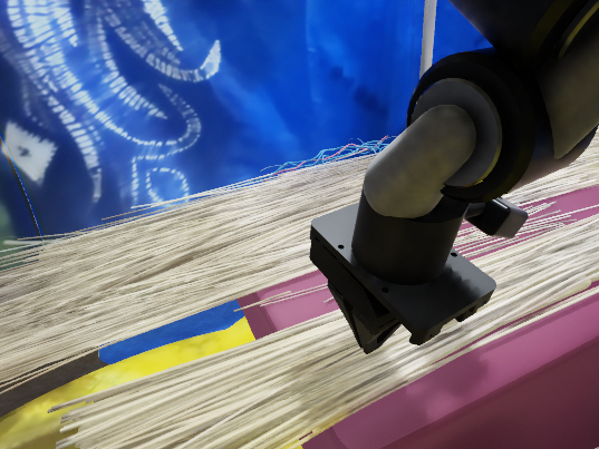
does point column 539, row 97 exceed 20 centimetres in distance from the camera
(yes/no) no
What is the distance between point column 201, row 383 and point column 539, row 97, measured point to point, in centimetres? about 27.1 centimetres
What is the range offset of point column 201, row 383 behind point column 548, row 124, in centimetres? about 15.8 centimetres
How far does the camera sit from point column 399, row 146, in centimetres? about 16.3 centimetres
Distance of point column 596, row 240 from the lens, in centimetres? about 43.3 centimetres
